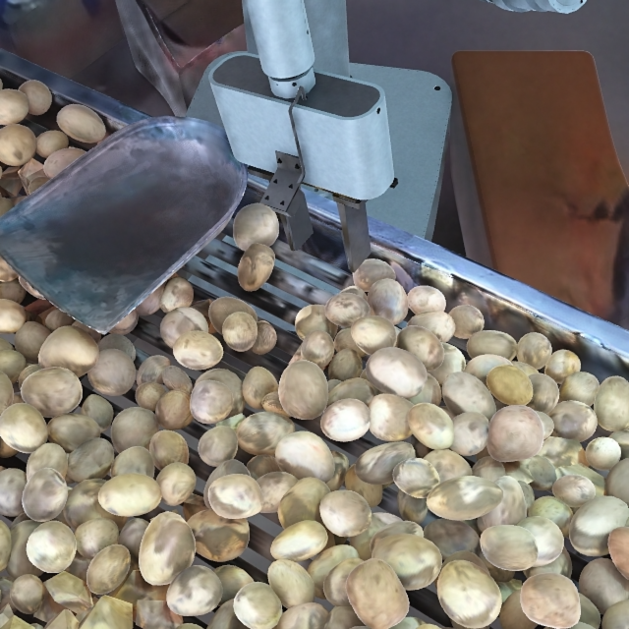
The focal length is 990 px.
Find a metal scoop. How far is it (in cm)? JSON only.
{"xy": [105, 247], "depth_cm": 99.6}
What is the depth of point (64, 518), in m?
0.861
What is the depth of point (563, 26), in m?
2.531
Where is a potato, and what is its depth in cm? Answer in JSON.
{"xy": [355, 306], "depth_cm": 94.7}
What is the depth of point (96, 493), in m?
0.846
